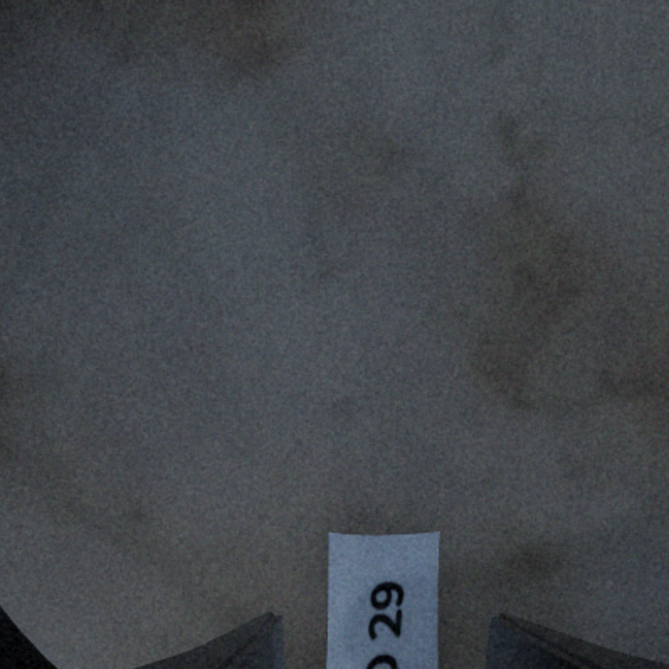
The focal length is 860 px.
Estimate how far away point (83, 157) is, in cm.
13.6
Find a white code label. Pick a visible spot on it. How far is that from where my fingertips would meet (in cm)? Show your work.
Where the fingertips would meet: at (385, 637), depth: about 12.8 cm
White code label: at (370, 632), depth: about 14.3 cm
Forward = object depth - fingertip depth = 14.3 - 12.8 = 1.5 cm
Right of the fingertips: about -0.2 cm
Down from the fingertips: about 0.4 cm
Distance = sqrt(forward^2 + right^2 + down^2) = sqrt(1.5^2 + (-0.2)^2 + 0.4^2) = 1.6 cm
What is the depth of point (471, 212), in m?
0.137
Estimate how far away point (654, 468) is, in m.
0.143
